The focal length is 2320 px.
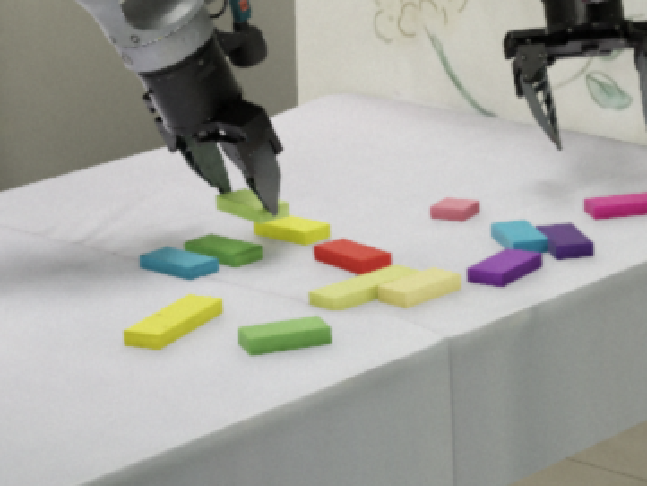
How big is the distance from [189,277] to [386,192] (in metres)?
0.286

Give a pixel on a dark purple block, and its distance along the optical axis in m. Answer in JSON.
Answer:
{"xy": [563, 246], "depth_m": 1.797}

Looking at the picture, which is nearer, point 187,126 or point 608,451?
point 187,126

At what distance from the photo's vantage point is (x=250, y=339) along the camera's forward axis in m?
1.609

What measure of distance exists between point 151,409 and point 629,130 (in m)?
0.760

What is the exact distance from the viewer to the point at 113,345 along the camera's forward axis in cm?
165.3

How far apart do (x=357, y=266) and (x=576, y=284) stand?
170 mm

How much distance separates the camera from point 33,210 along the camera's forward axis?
2022 mm

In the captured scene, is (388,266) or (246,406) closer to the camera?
(246,406)

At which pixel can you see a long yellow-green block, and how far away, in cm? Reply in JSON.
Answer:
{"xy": [361, 291], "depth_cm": 171.1}

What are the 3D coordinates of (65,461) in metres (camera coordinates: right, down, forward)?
(-0.160, 0.136, 1.437)

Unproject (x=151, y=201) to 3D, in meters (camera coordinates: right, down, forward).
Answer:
(-0.151, -0.036, 2.030)

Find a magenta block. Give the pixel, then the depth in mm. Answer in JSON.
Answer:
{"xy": [617, 205], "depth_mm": 1904}

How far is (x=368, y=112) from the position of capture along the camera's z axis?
2.303 metres

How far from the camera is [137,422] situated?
4.916 ft

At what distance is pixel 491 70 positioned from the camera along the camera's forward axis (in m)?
2.258

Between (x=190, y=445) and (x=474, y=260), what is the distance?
0.417 m

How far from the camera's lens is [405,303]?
1698 mm

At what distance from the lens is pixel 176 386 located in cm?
156.2

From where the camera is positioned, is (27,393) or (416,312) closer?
(27,393)

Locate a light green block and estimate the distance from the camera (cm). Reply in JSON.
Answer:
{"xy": [239, 207], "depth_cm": 185.8}

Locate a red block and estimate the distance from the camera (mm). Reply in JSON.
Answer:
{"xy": [334, 257], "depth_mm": 1808}
